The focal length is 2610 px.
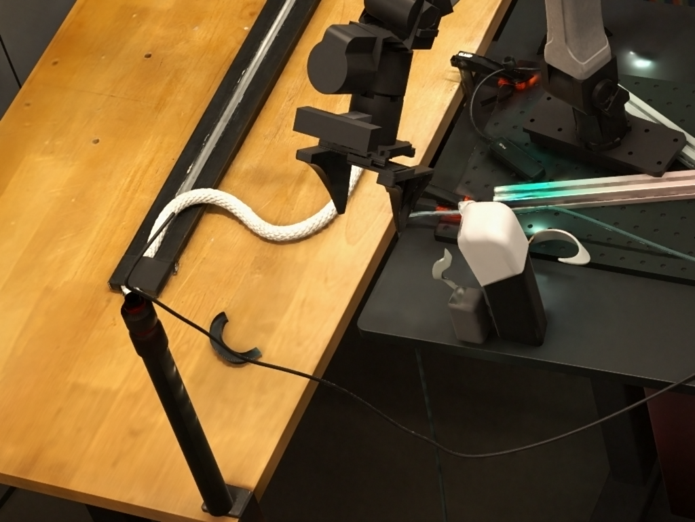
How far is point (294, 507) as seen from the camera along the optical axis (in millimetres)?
3911

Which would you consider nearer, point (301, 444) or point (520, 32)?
point (520, 32)

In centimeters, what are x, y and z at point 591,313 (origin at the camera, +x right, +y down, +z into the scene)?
(28.6, 6.2, 306.3)

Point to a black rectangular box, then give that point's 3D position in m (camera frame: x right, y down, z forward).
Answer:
(539, 171), at (0.235, -0.109, 3.196)

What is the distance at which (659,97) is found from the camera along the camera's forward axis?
3.254 meters

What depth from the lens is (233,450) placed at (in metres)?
3.059

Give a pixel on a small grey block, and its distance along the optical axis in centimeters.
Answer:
[466, 305], 302.2 centimeters

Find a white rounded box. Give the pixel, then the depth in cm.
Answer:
[494,232], 290.7 cm

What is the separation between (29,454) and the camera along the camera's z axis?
3.123 m

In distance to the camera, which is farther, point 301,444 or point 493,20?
point 301,444

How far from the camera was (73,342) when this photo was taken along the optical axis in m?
3.224

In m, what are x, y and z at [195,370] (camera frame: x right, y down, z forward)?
(-0.184, 0.131, 3.153)

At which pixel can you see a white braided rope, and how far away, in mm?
[311,228], 3244 mm

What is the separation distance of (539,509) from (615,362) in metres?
0.842

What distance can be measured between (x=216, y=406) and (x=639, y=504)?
816 mm

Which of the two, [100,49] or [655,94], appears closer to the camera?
[655,94]

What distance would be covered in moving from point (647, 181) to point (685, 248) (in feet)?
0.346

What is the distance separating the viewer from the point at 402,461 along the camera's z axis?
392.2 cm

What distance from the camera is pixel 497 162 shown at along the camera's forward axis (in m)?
3.239

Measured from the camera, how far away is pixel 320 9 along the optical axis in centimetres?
351.6

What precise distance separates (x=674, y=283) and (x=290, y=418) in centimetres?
47.9
